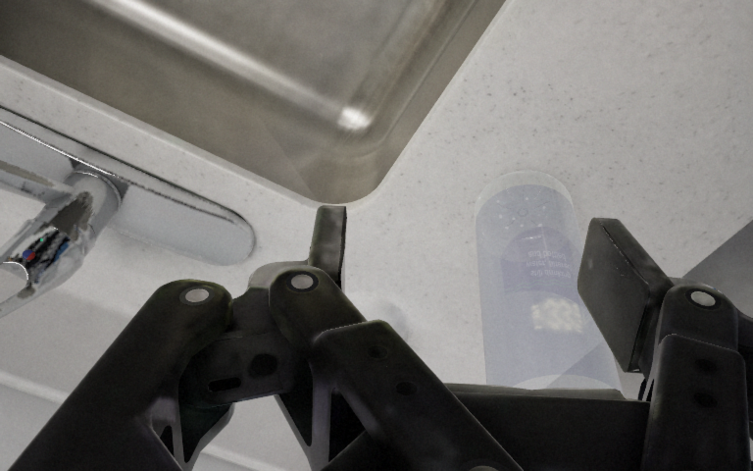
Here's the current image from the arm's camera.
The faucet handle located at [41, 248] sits 14.0 in from the gripper's fingertips.
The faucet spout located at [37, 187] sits 14.7 in from the gripper's fingertips.
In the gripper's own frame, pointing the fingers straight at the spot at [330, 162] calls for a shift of 2.4 in to the left and 5.1 in down.
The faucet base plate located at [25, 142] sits 16.5 in from the gripper's fingertips.
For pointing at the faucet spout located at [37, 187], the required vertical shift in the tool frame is down.
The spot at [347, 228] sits 14.1 in from the gripper's fingertips.
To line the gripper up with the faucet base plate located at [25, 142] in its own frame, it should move 10.8 in to the left and 3.0 in down.
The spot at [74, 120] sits 15.9 in from the gripper's fingertips.
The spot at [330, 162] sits 17.0 in from the gripper's fingertips.
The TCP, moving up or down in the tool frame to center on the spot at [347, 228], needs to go 6.0 in down.
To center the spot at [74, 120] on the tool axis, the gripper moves 9.5 in to the left and 2.4 in down.
